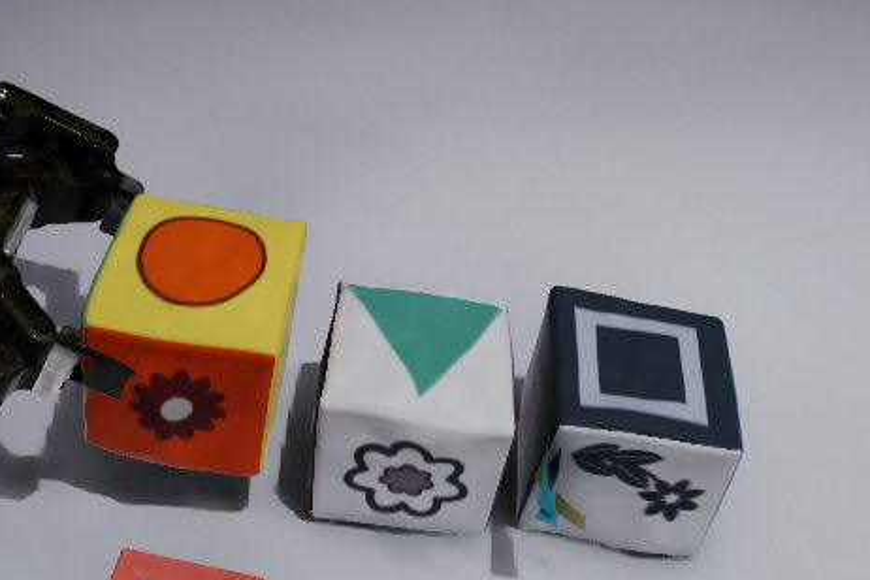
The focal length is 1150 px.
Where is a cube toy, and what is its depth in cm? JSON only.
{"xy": [398, 353], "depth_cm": 46.4}
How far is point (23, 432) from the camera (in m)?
0.509
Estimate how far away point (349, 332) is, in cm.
47.0
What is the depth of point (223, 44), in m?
0.775
